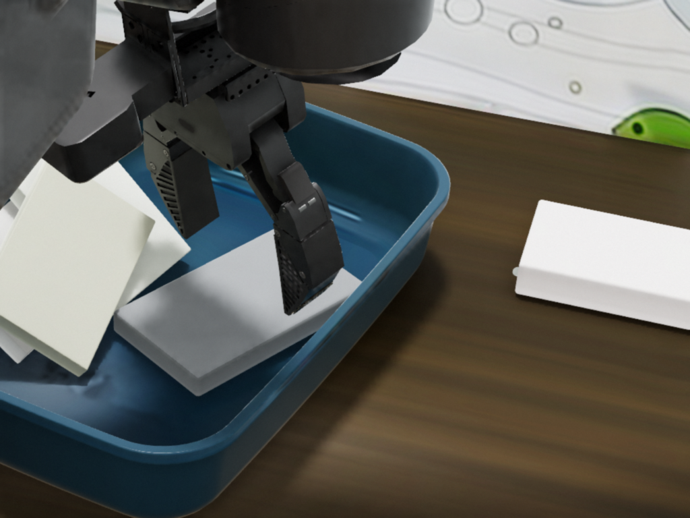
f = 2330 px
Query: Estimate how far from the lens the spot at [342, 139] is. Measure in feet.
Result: Close to 4.9 ft.
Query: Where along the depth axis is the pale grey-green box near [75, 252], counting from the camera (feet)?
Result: The camera is 4.5 ft from the pale grey-green box near [75, 252].
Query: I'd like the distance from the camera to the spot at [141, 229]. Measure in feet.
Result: 4.6 ft.
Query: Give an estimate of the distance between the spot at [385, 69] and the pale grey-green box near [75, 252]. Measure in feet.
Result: That's roughly 1.6 ft.
